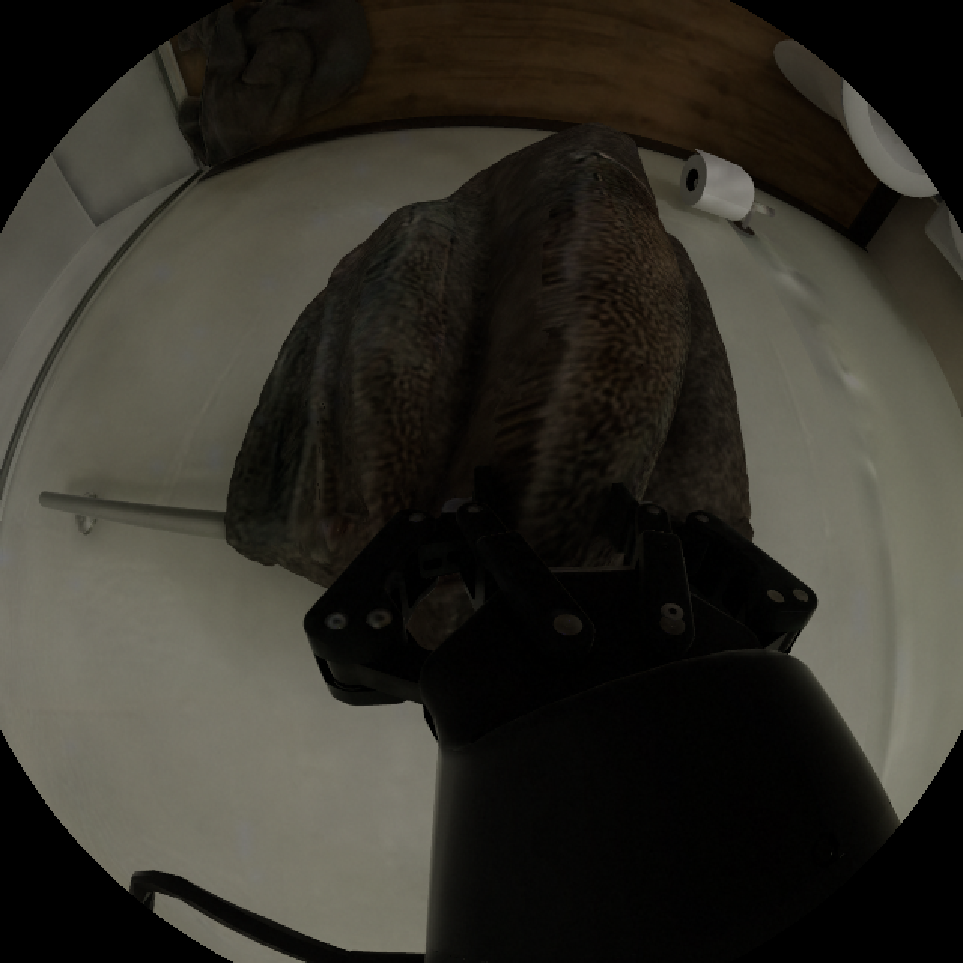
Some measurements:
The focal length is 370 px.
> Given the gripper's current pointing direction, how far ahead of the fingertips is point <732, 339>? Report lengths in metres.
0.246 m
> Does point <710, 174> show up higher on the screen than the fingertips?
yes
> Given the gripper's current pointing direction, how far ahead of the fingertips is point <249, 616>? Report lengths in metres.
0.029 m
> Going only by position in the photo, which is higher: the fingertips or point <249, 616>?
the fingertips
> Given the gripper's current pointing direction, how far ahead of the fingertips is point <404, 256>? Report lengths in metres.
0.114 m
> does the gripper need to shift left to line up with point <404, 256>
yes
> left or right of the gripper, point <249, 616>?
left
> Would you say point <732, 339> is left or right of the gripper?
right
